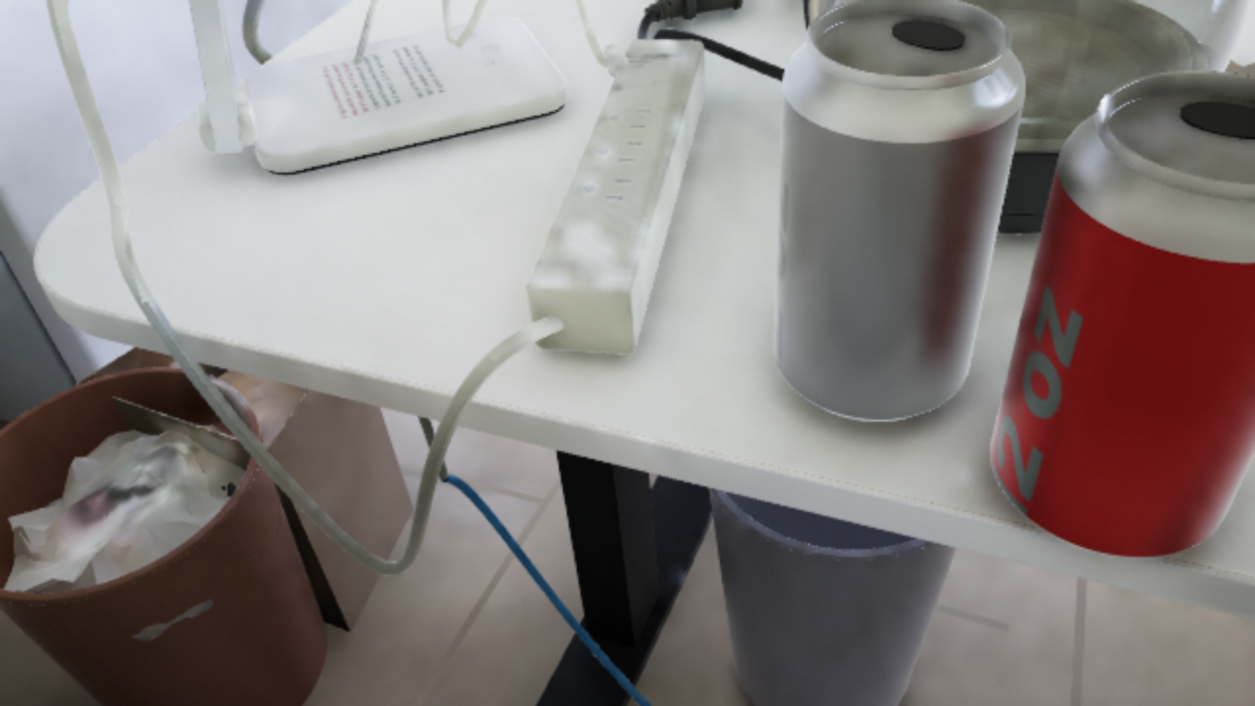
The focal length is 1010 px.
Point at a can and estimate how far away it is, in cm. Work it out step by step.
Location: (850, 326)
Edges: (778, 206), (999, 213)
Size in pixels = sqrt((999 - 778)^2 + (213 - 206)^2) = 221 px
Actual size ≈ 6.3 cm
Depth = focal length * actual size / size in pixels = 1010 * 6.3 / 221 = 28.8 cm
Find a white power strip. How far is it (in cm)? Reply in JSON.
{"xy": [661, 89], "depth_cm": 45.9}
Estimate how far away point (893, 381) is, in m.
0.314
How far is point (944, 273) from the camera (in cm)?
28.9
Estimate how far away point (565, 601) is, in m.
1.189
